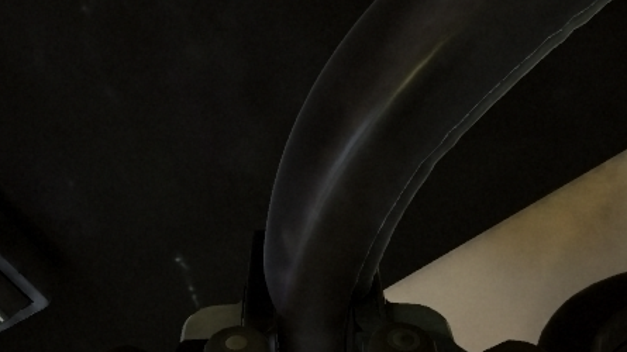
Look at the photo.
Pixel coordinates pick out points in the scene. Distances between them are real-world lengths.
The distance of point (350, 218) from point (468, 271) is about 0.188 metres.
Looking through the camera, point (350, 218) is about 0.105 metres away.
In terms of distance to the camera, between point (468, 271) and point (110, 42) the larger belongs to point (468, 271).
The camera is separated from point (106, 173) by 0.243 metres.
